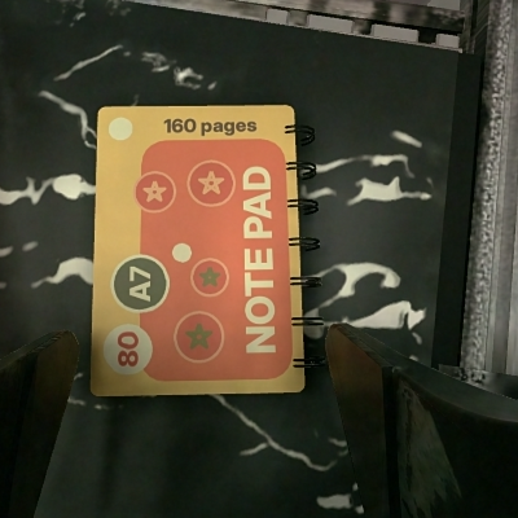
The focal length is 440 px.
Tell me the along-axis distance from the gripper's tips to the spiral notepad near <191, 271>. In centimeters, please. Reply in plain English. About 2.2 cm.
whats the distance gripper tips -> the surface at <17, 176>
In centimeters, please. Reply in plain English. 9.8 cm.
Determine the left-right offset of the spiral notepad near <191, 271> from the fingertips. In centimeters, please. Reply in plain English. Should be 0.4 cm to the left.
